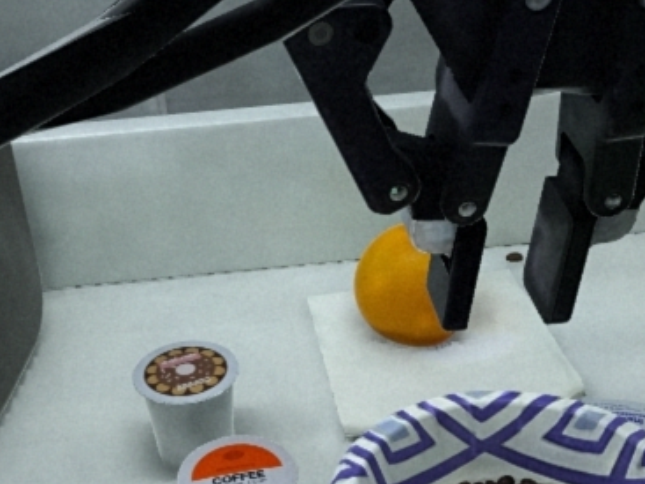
Input: Which is at less depth: the coffee pod at <232, 479> or the point at <449, 293>?
Output: point at <449, 293>
Input: The point at <644, 101> is how far from the camera? Give it in cm. No need to be exact. Digits only.
Output: 24
Input: Give me the depth of the point at <238, 328>. Give it in cm. No need to be exact. Digits only.
Output: 60
Input: Range to the point at <468, 338>? Give it in cm. No need to be exact. Digits only.
Output: 57
Input: Judging from the image, how far is the coffee pod at <232, 479> from the point at <459, 66>? Give it in cm. No need to be exact. Digits only.
Output: 23
Input: If I'm looking through this camera, how far away is the point at <137, 331>? Give it in cm. No need to be exact. Digits only.
Output: 60
Input: Is it the point at <459, 66> or the point at <211, 199> that's farther from the camera?
Output: point at <211, 199>
Input: How far do you reckon the point at <238, 328> is from the point at <644, 101>? Give it in cm. No need to be exact. Digits only.
Output: 38
